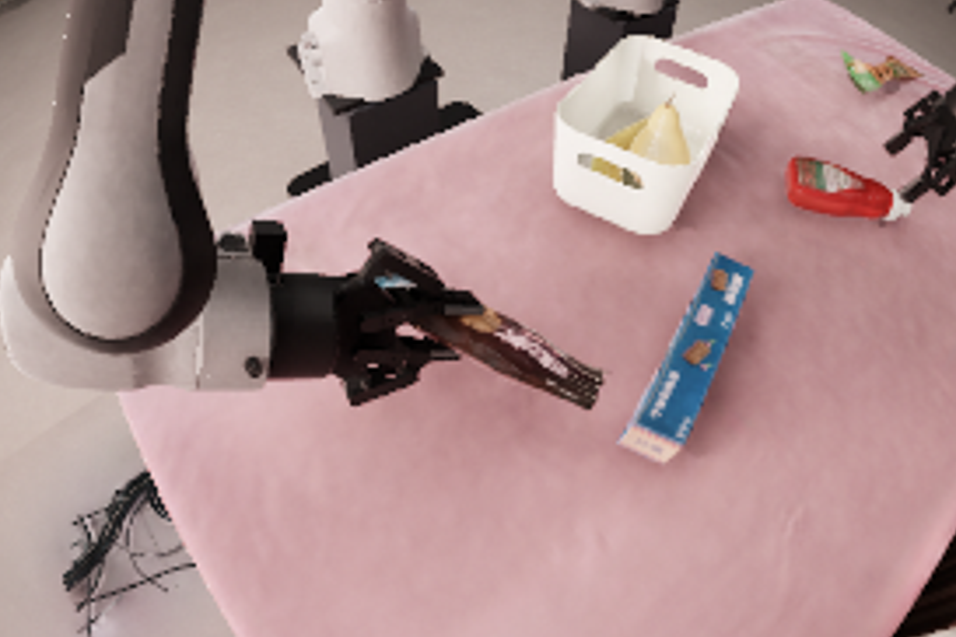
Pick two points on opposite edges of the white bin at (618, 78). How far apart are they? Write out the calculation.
Actual size: about 16.9 cm
Opposite edges: (565, 98), (707, 160)
Size in the image = sqrt((707 - 565)^2 + (160 - 98)^2) = 155 px
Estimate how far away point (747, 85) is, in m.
0.922
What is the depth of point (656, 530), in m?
0.465
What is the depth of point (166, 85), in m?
0.208
